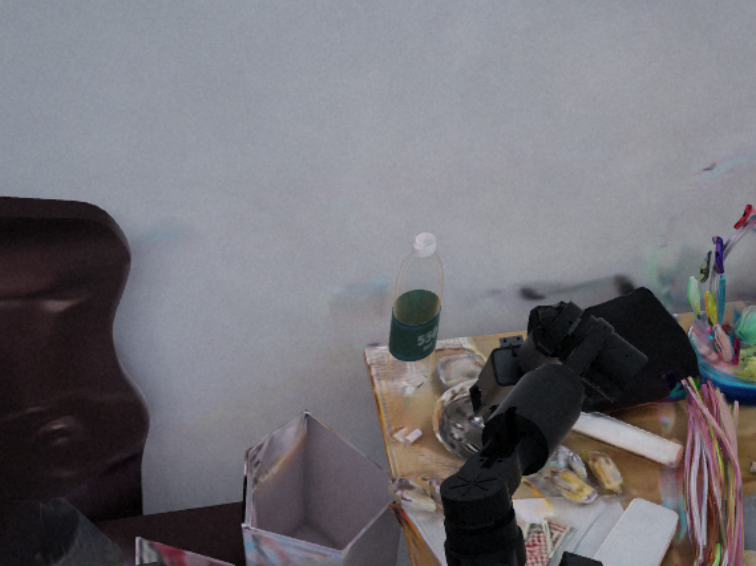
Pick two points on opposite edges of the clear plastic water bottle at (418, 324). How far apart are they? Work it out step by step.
True span: about 5.8 cm
Edge pixels: (390, 321), (438, 326)
Span in pixels = sqrt((438 - 390)^2 + (326 - 321)^2) = 48 px
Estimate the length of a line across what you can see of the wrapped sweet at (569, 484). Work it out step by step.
True span: about 6.6 cm
Edge pixels: (548, 470), (595, 501)
Span in pixels = sqrt((595 - 548)^2 + (501 - 470)^2) = 56 px
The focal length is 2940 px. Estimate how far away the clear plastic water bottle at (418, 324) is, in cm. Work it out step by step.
Depth = focal length * true span / span in pixels = 2940 * 5.8 / 48 = 355.2 cm
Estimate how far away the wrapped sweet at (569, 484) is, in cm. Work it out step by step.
Depth = focal length * true span / span in pixels = 2940 * 6.6 / 56 = 346.5 cm
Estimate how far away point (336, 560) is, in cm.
339.9
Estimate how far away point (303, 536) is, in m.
3.63
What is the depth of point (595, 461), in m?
3.42
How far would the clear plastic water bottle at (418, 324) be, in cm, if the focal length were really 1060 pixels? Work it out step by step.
Depth = focal length * true span / span in pixels = 1060 * 5.8 / 48 = 128.1 cm
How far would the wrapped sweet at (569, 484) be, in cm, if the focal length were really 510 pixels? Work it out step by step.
Depth = focal length * true span / span in pixels = 510 * 6.6 / 56 = 60.1 cm
